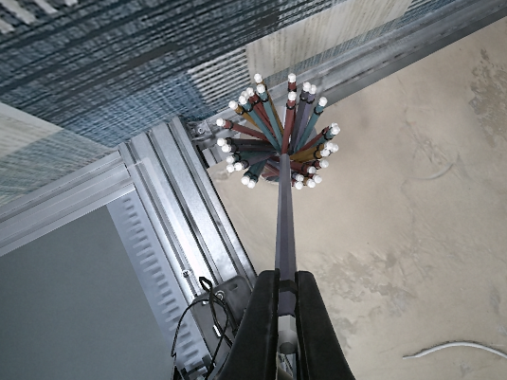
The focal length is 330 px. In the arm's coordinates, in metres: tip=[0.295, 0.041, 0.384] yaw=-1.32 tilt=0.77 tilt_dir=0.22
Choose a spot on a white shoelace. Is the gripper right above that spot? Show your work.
White shoelace: at (489, 349)
Spot straight below the gripper: (278, 229)
Gap right in the image ≈ 0.263 m
Gap up in the image ≈ -0.143 m
Image right, in the arm's axes = (cos(yaw), sin(yaw)) = (cos(-1.32), sin(-1.32)) = (0.248, -0.969)
Image up, in the arm's axes = (-sin(yaw), cos(yaw)) = (0.969, 0.248)
Move = gap right · image right + gap up · image up = 0.263 · (0.248, -0.969) + (-0.143) · (0.969, 0.248) = (-0.073, -0.290) m
New position = tip + move = (0.295, 0.041) + (-0.073, -0.290) = (0.222, -0.249) m
Distance to move = √((-0.073)² + (-0.290)²) = 0.299 m
Lined up (within 0.02 m)? 0.299 ≥ 0.02, so no
